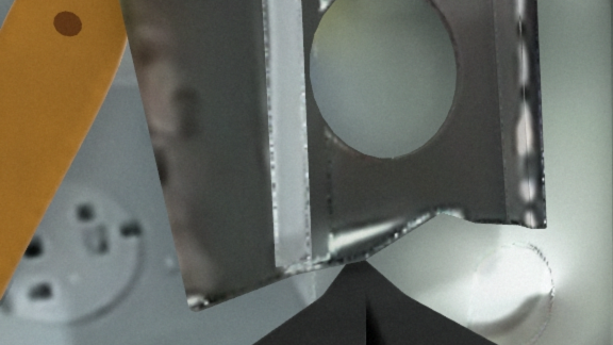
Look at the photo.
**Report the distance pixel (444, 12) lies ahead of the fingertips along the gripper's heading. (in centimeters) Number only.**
1.1

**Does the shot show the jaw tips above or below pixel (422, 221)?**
below

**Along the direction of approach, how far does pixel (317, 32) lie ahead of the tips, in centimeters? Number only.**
1.3

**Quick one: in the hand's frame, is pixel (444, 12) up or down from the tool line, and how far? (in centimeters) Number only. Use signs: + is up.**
6.4

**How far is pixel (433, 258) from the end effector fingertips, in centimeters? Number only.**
2.3

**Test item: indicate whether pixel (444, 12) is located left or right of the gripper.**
right

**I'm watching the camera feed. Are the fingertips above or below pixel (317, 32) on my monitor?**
below

